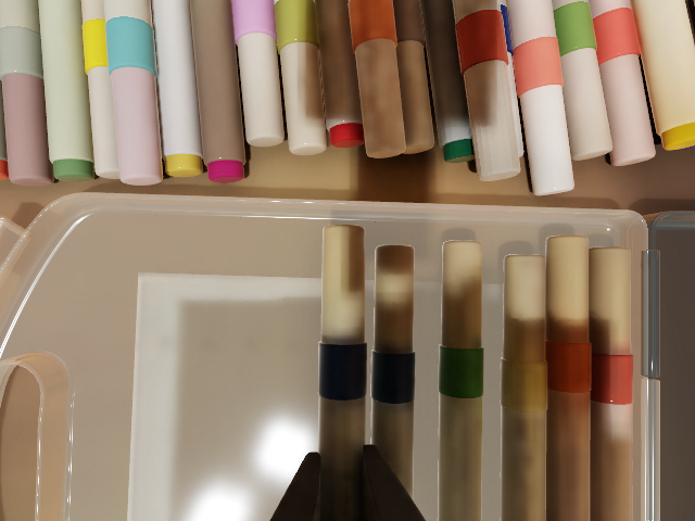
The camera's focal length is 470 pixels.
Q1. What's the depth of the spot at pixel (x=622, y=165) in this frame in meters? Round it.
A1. 0.13m

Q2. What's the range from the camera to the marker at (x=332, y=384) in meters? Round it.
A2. 0.10m

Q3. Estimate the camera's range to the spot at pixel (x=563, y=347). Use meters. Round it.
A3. 0.11m

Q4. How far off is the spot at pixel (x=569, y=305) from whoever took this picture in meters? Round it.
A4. 0.11m

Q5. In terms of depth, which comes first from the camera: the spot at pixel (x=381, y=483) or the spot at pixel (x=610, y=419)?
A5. The spot at pixel (x=381, y=483)

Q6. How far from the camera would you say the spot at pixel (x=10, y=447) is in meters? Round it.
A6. 0.12m

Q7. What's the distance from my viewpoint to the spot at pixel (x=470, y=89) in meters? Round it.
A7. 0.11m

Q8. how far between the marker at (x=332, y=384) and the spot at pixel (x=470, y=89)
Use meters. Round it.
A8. 0.08m

